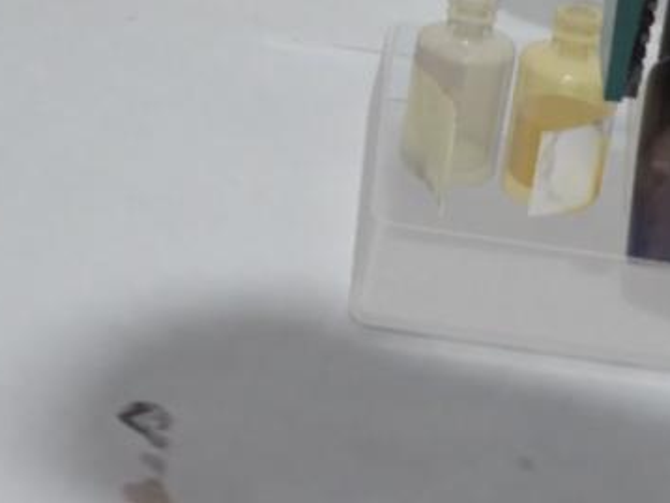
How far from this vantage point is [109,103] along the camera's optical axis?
734 millimetres

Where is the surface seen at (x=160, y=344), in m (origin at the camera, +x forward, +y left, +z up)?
(0.625, 0.038, -0.021)

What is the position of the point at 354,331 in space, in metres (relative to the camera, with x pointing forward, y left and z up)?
(0.642, -0.004, -0.018)

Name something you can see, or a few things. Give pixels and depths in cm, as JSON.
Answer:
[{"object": "small bottle", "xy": [543, 139], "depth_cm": 68.4}, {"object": "labelled clear bottle", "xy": [436, 143], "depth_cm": 69.5}]

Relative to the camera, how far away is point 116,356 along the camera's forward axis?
61.9 cm

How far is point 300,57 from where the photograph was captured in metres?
0.776

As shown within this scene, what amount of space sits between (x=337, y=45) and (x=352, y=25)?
1.7cm

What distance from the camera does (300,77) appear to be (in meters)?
0.764

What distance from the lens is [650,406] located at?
629mm

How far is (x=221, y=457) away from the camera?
587mm

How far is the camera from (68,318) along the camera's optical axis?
24.83 inches

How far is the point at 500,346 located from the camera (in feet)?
2.114
